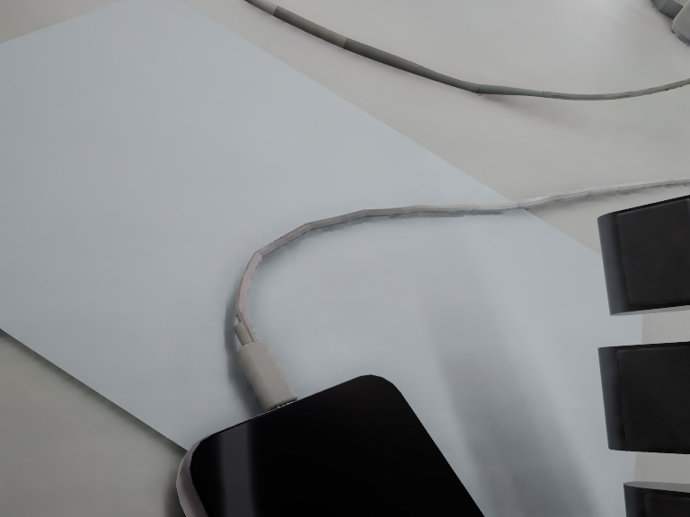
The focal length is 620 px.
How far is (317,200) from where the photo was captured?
10.40 inches

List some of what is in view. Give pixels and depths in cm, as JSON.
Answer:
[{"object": "charging lead plug", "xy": [260, 369], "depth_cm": 18.3}, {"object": "grey cable", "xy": [363, 48], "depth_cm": 37.0}, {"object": "thin cord", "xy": [290, 237], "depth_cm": 23.4}]

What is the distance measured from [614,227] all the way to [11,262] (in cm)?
17.8

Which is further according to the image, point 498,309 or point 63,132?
point 498,309

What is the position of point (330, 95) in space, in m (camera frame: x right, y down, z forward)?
(-0.008, -0.085, 0.327)

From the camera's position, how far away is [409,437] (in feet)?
0.59

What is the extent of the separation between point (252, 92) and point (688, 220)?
0.678 ft

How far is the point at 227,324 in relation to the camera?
20.4 centimetres

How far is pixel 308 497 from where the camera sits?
6.21 inches

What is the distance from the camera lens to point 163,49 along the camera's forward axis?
0.30m

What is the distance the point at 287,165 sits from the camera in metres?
0.27

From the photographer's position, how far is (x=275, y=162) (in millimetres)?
271

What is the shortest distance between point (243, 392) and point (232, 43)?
0.681ft

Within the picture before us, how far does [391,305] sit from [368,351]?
0.03 m

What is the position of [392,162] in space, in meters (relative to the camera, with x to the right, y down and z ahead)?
(0.023, -0.047, 0.306)

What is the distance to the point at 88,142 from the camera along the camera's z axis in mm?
237

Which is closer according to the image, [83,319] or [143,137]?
[83,319]

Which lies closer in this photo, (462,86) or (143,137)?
(143,137)
